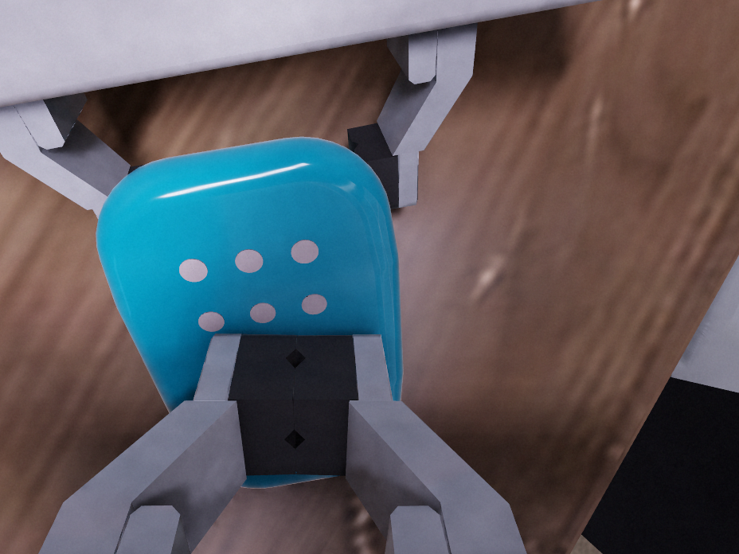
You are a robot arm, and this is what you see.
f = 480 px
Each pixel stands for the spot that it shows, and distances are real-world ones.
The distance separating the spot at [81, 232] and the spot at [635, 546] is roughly 38.9 cm.
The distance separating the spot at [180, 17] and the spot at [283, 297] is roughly 5.0 cm.
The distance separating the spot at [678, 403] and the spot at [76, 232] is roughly 40.9 cm.
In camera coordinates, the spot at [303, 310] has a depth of 8.4 cm.
